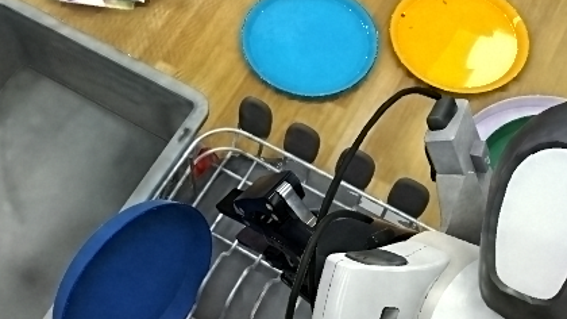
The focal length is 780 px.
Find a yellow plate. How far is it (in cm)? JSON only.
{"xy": [465, 27], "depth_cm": 102.7}
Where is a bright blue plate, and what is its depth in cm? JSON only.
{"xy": [335, 34], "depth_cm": 102.4}
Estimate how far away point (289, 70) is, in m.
1.00
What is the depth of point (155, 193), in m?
0.79
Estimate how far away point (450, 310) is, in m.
0.41
